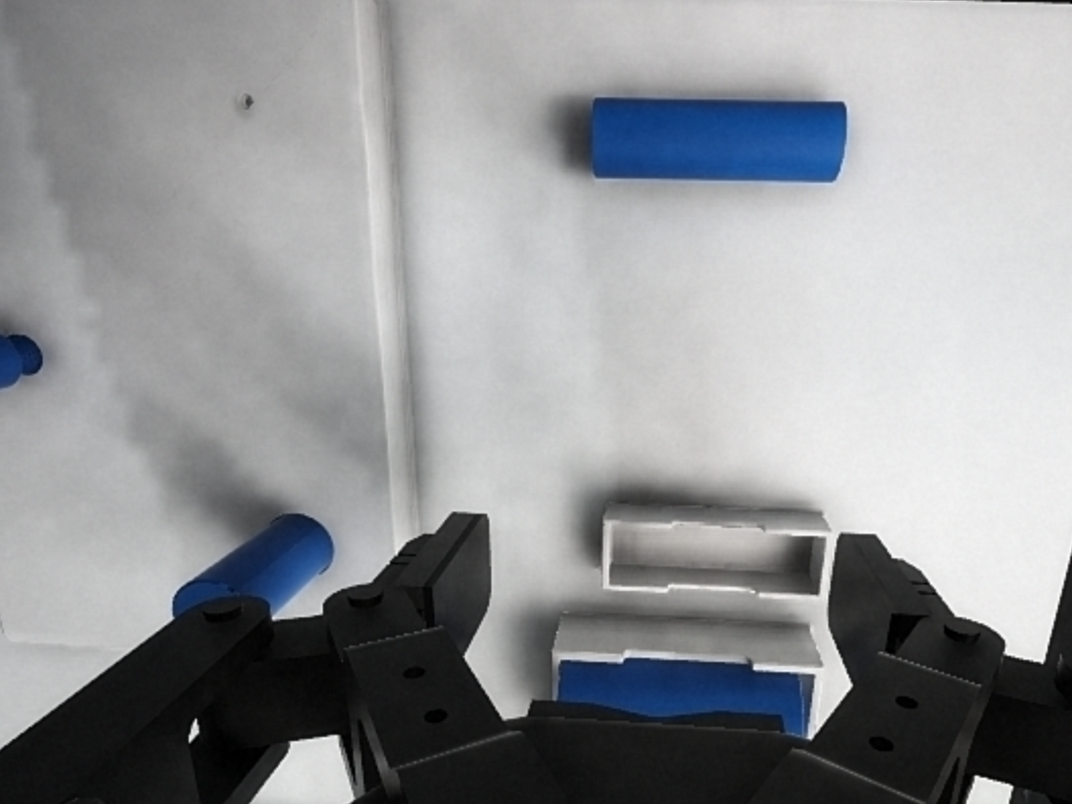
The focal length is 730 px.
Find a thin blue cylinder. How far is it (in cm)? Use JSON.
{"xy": [618, 139], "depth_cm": 14.4}
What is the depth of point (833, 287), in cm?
16.6
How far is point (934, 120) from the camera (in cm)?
15.4
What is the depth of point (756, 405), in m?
0.17
